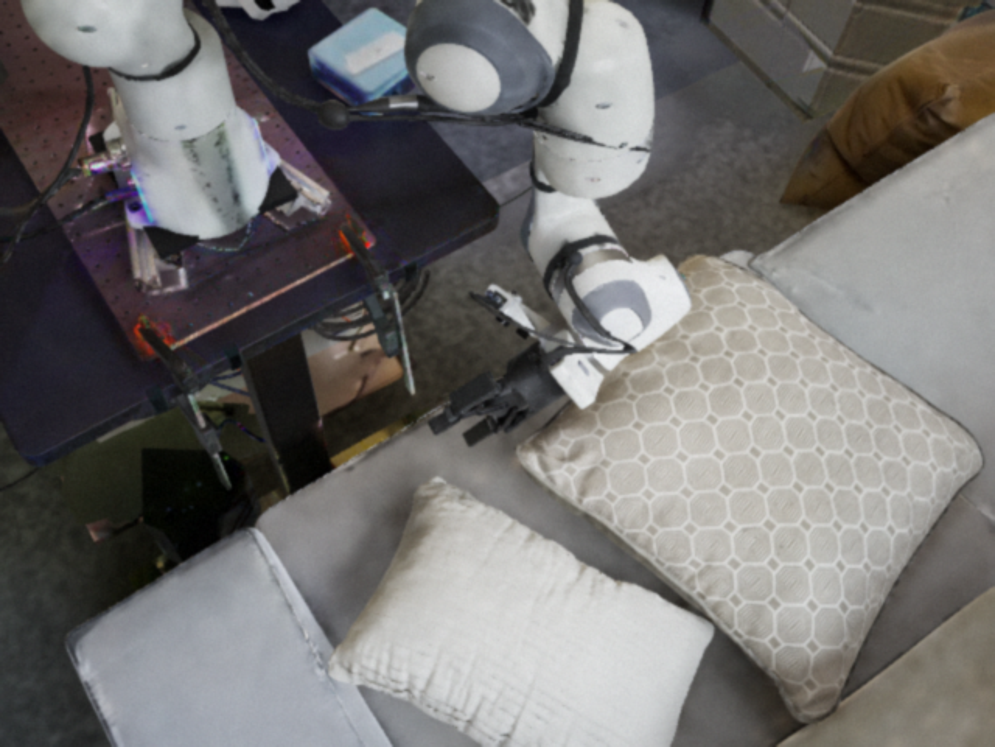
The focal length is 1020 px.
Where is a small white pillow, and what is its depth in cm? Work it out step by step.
Pixel: (492, 599)
Edge pixels: (384, 576), (676, 727)
Apparent size = sqrt((676 - 384)^2 + (727 - 576)^2) = 329 px
Physical size: about 38.2 cm
Depth = focal length * physical size / apparent size = 1020 * 38.2 / 329 = 118.4 cm
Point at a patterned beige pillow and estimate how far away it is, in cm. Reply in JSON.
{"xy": [742, 441], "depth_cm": 127.3}
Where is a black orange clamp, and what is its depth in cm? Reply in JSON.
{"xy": [153, 344], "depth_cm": 108.3}
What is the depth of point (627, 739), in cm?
114.4
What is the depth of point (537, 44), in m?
0.789
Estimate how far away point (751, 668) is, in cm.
131.7
